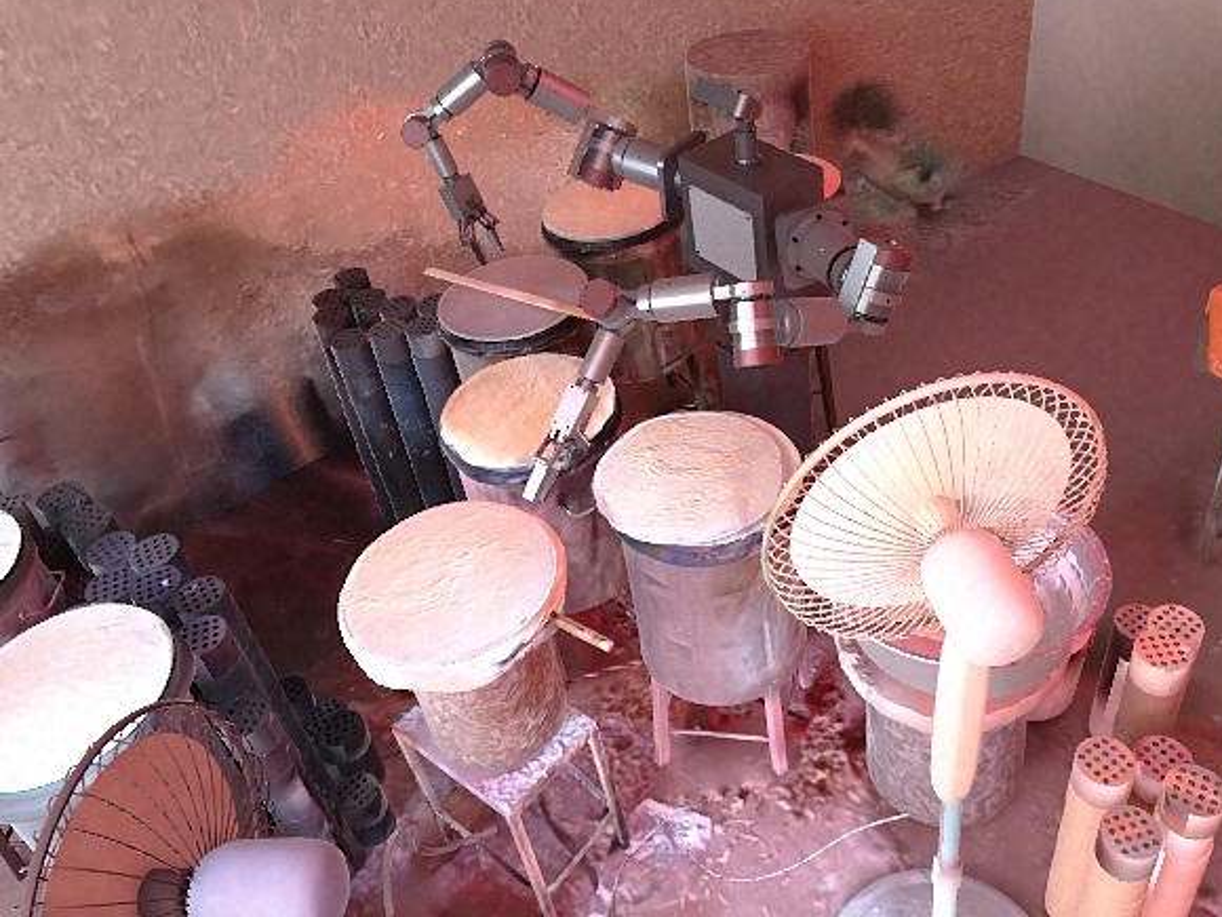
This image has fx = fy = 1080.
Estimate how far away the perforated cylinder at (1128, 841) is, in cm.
178.6
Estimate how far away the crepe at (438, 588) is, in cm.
184.7
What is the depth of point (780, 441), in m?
2.190
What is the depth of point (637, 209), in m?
2.996
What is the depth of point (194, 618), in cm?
210.4
